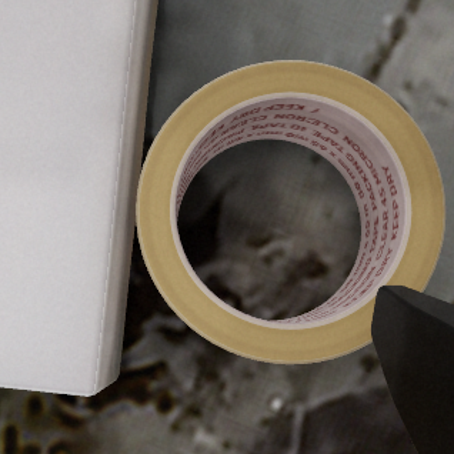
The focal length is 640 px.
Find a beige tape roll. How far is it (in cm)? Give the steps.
Location: (393, 210)
Opposite edges: (181, 318), (396, 102)
Size in pixels = √((396 - 181)² + (318 - 102)²) = 305 px
Physical size ≈ 9.7 cm
Distance from the camera = focal length × physical size / size in pixels = 640 × 9.7 / 305 = 20.4 cm
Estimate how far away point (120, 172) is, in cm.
21.0
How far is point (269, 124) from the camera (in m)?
0.234
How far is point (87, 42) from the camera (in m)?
0.210
